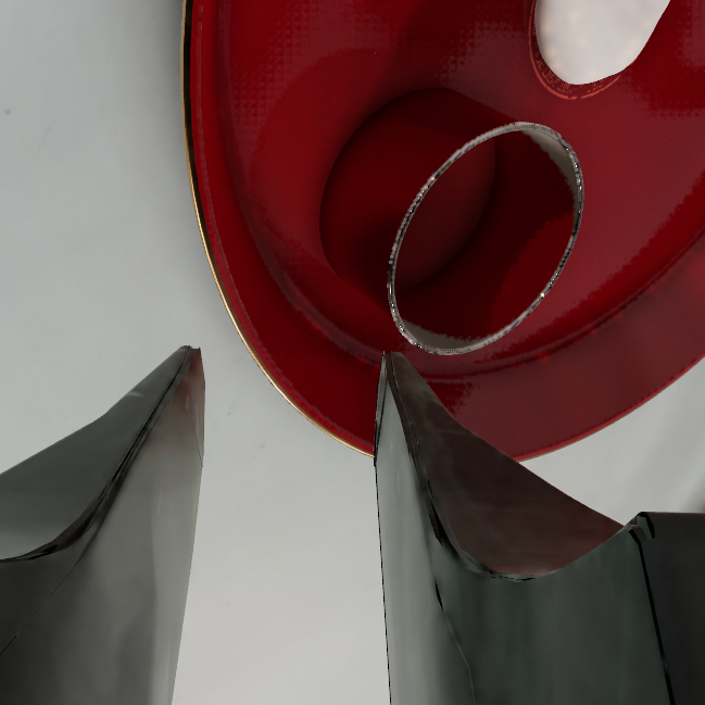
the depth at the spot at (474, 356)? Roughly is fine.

33 centimeters

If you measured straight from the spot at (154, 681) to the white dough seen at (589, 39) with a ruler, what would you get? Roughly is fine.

23 centimeters

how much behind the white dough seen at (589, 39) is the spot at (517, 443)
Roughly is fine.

6 centimeters

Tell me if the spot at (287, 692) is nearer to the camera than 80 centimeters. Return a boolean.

True

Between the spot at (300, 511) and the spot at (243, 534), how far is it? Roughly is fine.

2 centimeters

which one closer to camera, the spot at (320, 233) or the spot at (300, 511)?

The spot at (320, 233)

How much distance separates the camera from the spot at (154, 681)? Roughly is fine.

11 centimeters

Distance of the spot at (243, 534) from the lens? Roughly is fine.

32 centimeters

